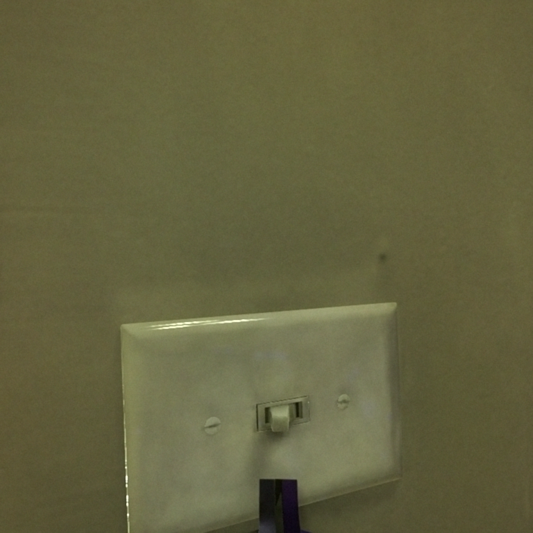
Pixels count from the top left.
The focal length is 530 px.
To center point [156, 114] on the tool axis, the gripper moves 4.5 centimeters left and 13.5 centimeters up.
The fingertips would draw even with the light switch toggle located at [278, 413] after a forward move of 2.6 centimeters.
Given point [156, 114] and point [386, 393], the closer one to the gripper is point [386, 393].
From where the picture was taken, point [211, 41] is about 20.8 centimeters away.
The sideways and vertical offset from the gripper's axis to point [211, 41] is 2.6 centimeters left and 16.5 centimeters up.
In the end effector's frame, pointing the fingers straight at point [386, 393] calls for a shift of 5.0 centimeters right and 1.7 centimeters up.
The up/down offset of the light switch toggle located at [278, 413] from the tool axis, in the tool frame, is 2.2 centimeters up.
